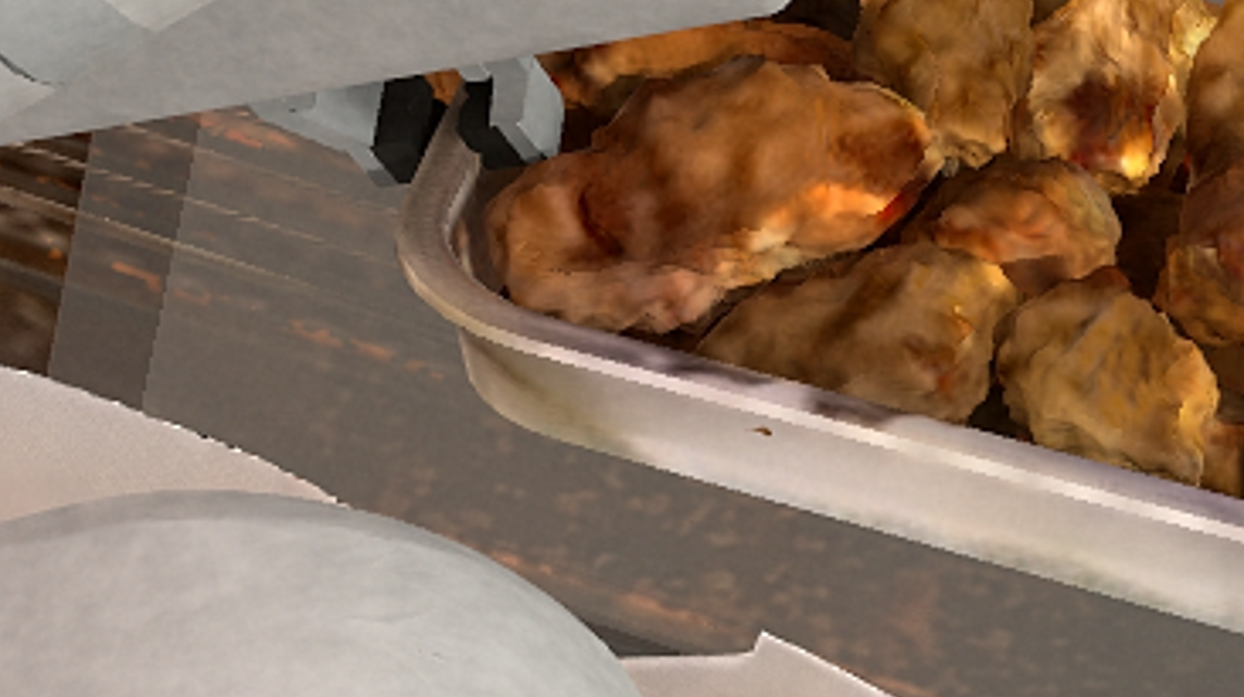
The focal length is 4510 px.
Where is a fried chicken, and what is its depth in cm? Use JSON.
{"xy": [1079, 385], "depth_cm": 86.9}
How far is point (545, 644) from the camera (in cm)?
55.0
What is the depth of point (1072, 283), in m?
0.884
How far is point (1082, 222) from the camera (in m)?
0.931
